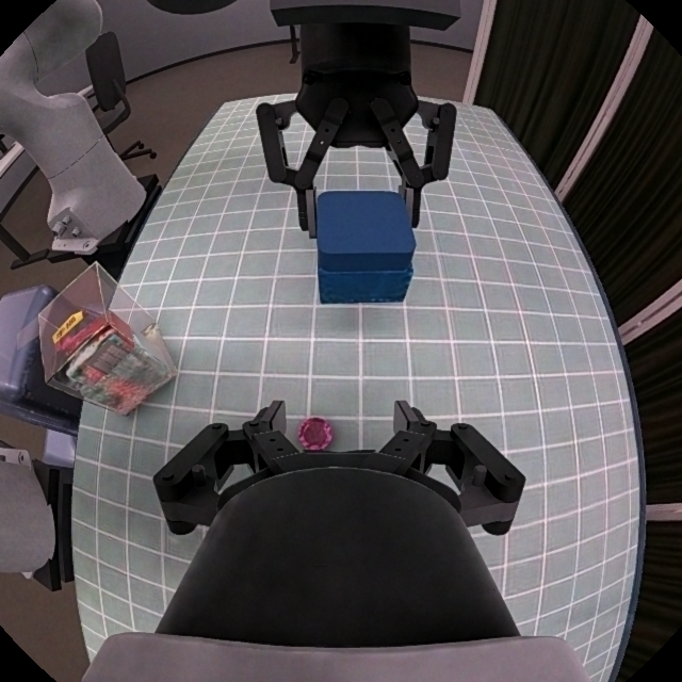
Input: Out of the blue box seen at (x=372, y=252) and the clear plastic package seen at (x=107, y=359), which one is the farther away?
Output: the clear plastic package
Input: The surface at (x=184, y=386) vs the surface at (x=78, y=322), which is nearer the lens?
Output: the surface at (x=78, y=322)
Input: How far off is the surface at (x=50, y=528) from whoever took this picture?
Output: approximately 19.4 centimetres
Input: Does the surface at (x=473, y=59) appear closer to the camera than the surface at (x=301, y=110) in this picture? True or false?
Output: false
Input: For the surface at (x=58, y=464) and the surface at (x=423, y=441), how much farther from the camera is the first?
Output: approximately 42.4 centimetres
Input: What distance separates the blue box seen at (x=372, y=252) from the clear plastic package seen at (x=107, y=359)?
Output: approximately 22.6 centimetres
